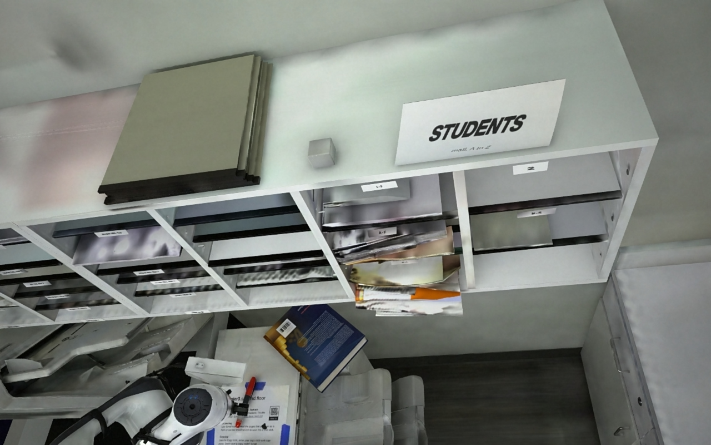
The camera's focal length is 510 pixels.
Going straight from the blue book at (x=314, y=355) to the drawer at (x=626, y=366) covers 92.9 cm.
Going straight from the white sign at (x=425, y=121) to the envelope at (x=419, y=250) covers 27.8 cm.
Taking its longest dimension, the white sign measures about 21.0 cm.
The width of the white sign is 8.7 cm.
For the white sign versus the blue book, the deeper object is the blue book.
